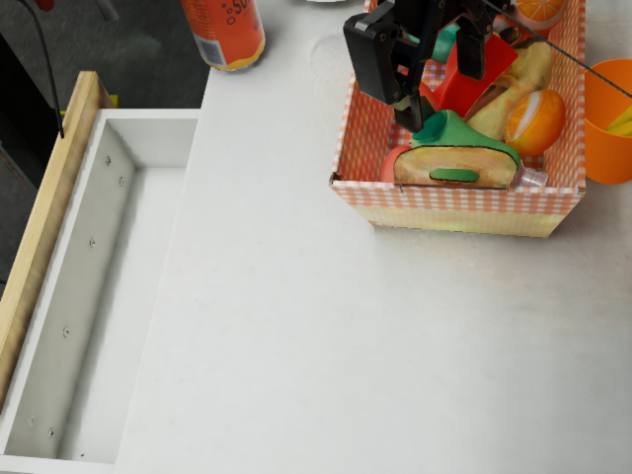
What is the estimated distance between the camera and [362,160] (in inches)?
23.74

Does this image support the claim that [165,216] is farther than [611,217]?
Yes

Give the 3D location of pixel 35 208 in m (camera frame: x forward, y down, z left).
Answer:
(0.743, -0.028, 0.275)

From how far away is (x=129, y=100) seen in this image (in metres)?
1.926

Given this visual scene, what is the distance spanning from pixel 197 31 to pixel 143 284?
11.17 inches

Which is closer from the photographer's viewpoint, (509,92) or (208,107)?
(509,92)

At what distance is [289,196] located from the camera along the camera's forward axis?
2.174 feet

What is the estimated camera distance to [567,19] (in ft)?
2.074

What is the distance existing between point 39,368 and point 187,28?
1492 millimetres

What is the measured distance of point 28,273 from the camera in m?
0.707

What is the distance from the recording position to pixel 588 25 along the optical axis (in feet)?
2.339

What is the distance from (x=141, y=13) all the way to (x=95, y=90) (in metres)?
1.355

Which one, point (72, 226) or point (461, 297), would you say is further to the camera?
point (72, 226)

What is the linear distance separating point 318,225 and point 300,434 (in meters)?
0.178

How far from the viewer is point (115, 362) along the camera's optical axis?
0.782 m

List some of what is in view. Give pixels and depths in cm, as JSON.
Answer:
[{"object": "orange", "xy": [541, 118], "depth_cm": 56.7}]

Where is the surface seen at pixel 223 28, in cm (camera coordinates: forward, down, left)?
(68.8, -19.0, 8.4)

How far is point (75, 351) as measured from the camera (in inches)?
30.42
